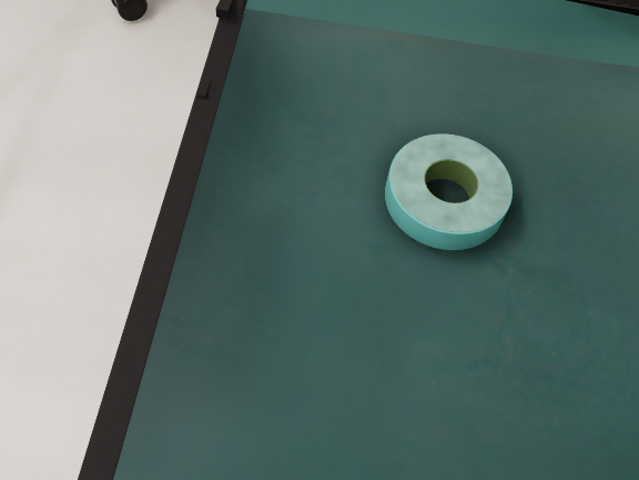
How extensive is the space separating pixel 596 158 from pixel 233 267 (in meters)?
0.170

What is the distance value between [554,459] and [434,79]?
0.181 meters

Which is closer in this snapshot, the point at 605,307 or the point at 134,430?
the point at 134,430

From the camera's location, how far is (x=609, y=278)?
1.008 feet

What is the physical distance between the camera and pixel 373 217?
1.032 ft

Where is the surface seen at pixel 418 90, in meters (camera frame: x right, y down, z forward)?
(0.046, -0.070, 0.355)

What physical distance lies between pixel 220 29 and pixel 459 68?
4.61 inches

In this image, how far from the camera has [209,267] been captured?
0.971 feet

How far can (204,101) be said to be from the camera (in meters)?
0.342

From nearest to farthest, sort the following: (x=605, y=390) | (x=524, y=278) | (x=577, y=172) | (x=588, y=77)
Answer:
(x=605, y=390) → (x=524, y=278) → (x=577, y=172) → (x=588, y=77)

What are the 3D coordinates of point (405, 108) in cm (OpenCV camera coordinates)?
(3.9, -6.0, 34.8)

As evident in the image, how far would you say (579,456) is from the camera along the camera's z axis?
0.267m

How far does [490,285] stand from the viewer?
11.86 inches

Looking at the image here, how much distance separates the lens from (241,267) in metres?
0.297

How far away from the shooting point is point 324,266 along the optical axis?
0.300 metres

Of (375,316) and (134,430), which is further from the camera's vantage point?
(375,316)

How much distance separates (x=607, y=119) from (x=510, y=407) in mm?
155

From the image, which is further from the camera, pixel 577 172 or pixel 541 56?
pixel 541 56

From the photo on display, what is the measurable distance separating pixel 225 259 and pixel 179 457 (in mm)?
79

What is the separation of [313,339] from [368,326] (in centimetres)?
2.2

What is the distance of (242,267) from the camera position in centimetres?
29.7

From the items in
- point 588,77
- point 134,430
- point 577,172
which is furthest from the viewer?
point 588,77

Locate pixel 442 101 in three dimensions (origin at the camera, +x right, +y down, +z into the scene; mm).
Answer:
(57, -64, 352)
